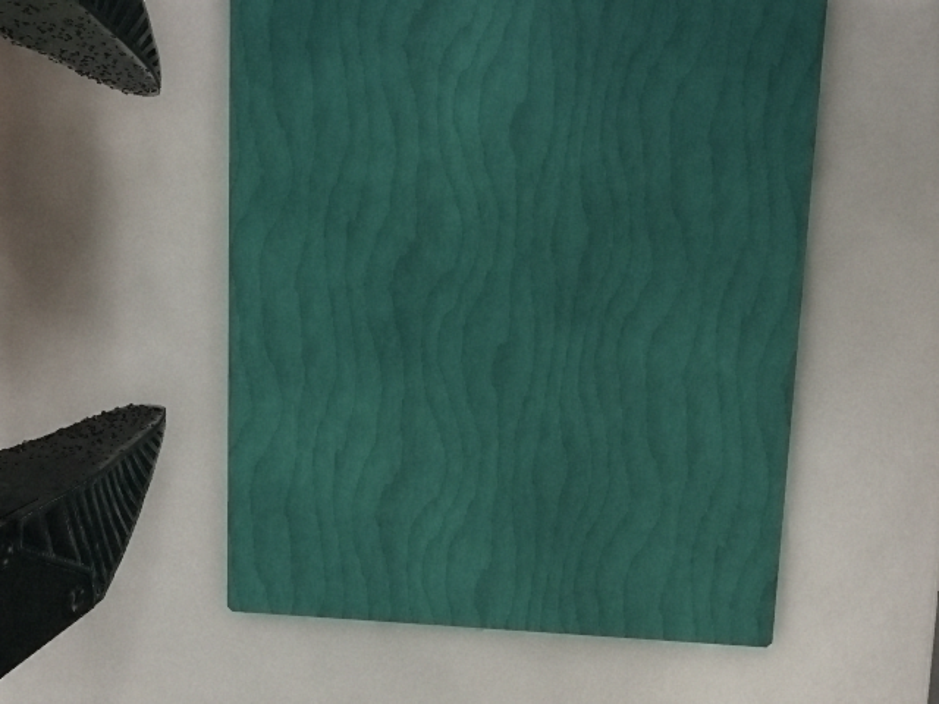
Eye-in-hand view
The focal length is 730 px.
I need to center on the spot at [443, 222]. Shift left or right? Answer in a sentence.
Relative to my fingers, the spot at [443, 222] is on my right.
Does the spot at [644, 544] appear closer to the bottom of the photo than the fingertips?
Yes.
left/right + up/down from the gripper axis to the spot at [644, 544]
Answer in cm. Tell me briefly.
The gripper should go 12.8 centimetres right and 7.9 centimetres down.
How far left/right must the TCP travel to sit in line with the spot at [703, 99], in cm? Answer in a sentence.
Laterally, the spot at [703, 99] lies away from the gripper tips by 14.0 centimetres right.
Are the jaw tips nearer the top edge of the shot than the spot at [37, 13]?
No.
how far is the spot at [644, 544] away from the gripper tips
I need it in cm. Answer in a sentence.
Distance from the claw tips to the spot at [644, 544] is estimated at 15.1 centimetres.
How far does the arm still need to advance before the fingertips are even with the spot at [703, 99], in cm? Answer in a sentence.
Depth-wise, along the approach, the spot at [703, 99] lies in front of the fingers by 0.7 centimetres.
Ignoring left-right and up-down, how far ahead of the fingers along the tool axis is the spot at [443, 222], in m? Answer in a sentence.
The gripper's remaining advance to be level with the spot at [443, 222] is 0.007 metres.
